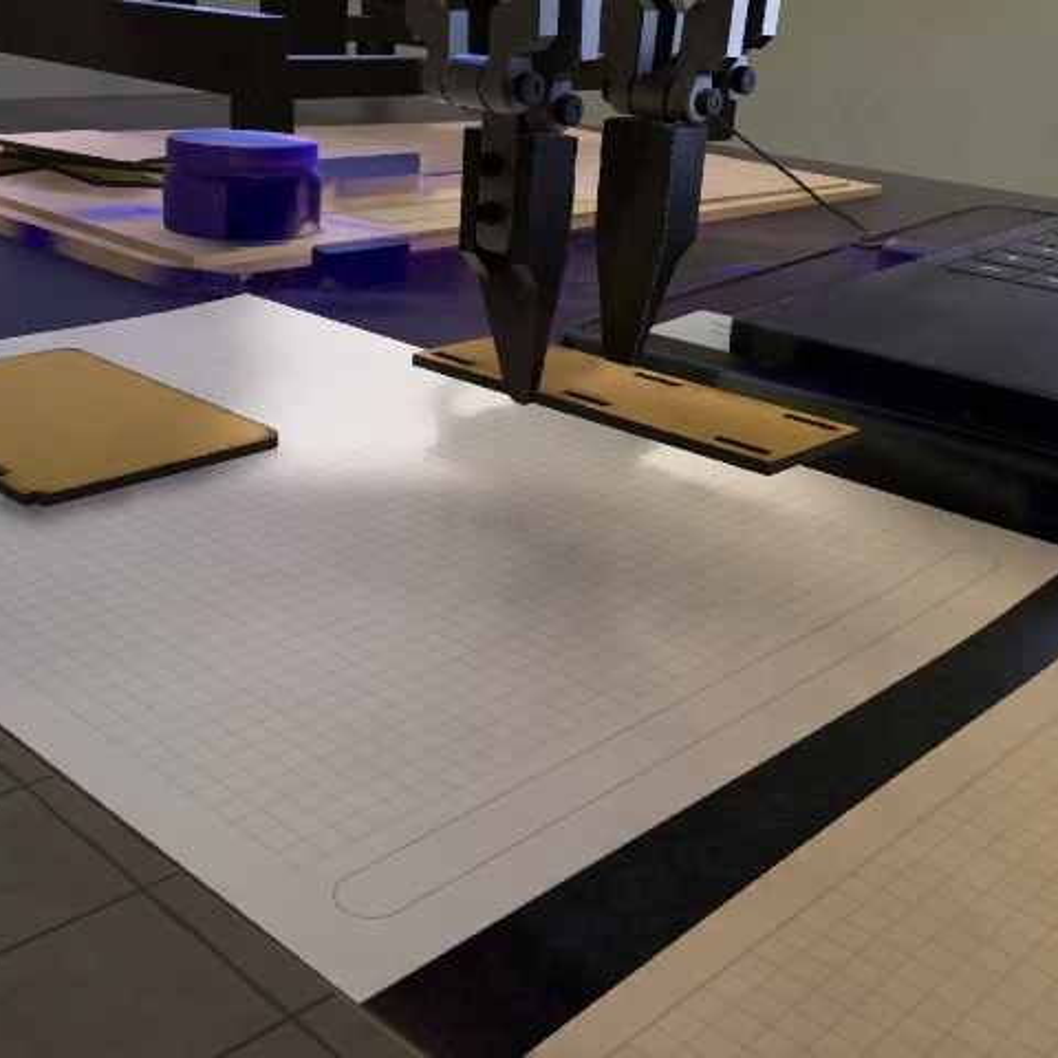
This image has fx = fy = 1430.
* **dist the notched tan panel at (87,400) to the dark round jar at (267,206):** 19.1 centimeters
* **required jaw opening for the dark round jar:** 6.1 centimeters
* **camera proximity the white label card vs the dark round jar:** the white label card
